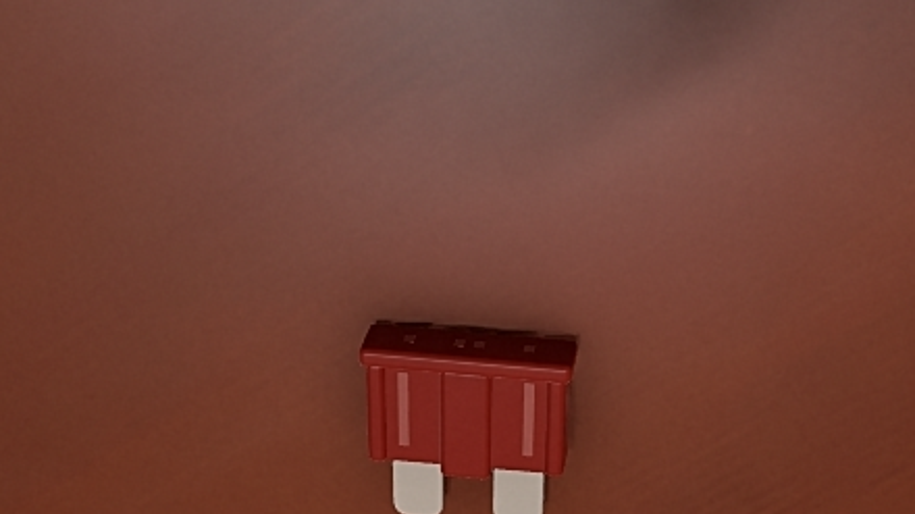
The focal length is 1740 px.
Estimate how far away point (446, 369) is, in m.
0.158
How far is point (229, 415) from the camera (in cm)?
16.7
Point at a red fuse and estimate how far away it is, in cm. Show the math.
Location: (429, 410)
Opposite edges: (368, 418), (567, 434)
Apparent size = sqrt((567 - 368)**2 + (434 - 418)**2) = 200 px
Physical size ~ 1.8 cm
Distance = focal length * physical size / apparent size = 1740 * 1.8 / 200 = 15.7 cm
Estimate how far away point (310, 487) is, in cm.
17.1
